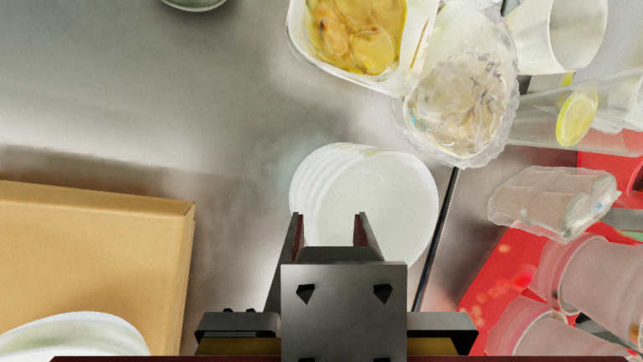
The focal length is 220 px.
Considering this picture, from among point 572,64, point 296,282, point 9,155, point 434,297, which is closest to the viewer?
point 296,282

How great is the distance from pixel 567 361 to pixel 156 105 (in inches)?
11.56

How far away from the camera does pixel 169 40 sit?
0.674 ft

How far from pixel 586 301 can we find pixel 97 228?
57.3cm

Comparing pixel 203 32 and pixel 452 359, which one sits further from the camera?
pixel 203 32

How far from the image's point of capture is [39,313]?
14.4 cm

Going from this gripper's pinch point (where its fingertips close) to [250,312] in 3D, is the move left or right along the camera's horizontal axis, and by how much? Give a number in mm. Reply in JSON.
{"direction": "left", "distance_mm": 29}

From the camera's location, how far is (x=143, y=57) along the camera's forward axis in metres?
0.202

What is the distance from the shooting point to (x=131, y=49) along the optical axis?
19.8 centimetres

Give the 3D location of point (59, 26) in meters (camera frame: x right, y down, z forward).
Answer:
(-0.212, -0.125, 0.181)

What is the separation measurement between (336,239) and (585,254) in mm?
410

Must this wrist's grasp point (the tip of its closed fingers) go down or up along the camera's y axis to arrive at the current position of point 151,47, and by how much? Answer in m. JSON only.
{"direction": "up", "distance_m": 0.152}

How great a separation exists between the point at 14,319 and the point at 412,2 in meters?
0.427

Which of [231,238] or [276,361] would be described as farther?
[231,238]

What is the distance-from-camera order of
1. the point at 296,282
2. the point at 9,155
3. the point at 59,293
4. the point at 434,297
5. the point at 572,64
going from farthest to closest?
1. the point at 434,297
2. the point at 572,64
3. the point at 9,155
4. the point at 59,293
5. the point at 296,282

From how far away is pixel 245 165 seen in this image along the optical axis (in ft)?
0.806

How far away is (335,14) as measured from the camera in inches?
8.83

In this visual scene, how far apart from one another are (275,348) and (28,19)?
0.299 meters

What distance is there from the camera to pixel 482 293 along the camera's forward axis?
37.3 cm

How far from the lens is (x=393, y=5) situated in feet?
0.793

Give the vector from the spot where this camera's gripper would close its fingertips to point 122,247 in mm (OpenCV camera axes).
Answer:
(-140, 14, 5)

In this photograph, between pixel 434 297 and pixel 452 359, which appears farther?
pixel 434 297

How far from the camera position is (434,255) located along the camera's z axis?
1.194 ft

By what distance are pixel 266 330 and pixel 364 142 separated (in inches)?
9.75

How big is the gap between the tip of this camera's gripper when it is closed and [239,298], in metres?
0.195

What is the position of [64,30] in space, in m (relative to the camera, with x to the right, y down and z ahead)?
(-0.210, -0.123, 0.182)

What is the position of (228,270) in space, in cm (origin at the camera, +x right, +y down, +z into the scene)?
(-10.7, 10.4, 26.0)
